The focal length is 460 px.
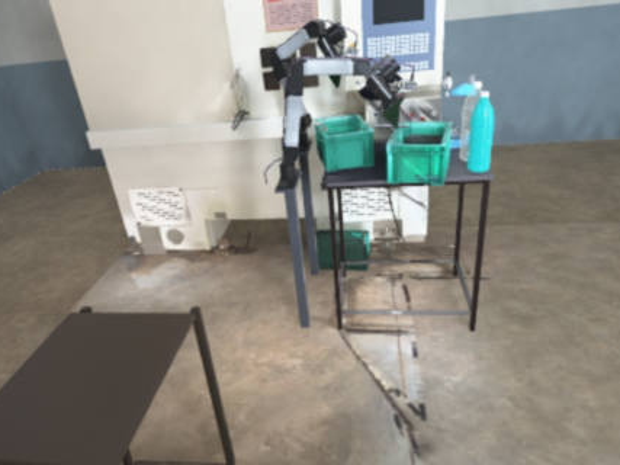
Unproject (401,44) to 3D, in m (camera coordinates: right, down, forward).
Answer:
(0.411, -0.846, 2.065)

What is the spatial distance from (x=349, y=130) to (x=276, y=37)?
601 mm

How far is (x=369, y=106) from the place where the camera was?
2.119 metres

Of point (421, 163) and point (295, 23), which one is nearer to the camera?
point (421, 163)

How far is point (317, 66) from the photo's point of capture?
64.51 inches

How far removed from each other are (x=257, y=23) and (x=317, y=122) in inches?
24.45

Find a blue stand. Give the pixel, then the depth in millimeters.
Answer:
[466,89], 1951 millimeters

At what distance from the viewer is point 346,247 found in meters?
2.545

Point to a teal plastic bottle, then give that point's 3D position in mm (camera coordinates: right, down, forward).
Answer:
(481, 162), at (640, -263, 1725)

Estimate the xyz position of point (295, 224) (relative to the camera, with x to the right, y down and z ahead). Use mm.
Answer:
(-62, -34, 1937)

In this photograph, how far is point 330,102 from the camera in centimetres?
235.2

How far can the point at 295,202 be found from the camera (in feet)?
6.205

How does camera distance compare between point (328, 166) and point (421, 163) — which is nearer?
point (421, 163)

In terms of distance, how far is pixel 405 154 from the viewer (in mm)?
1678

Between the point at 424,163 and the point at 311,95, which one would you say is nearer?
the point at 424,163

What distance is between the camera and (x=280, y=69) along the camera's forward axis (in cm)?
208.2

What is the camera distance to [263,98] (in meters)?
2.378

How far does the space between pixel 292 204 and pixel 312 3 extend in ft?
3.265

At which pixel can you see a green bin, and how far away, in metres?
(405, 160), 1.689 metres

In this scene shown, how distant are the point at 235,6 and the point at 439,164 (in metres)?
1.292
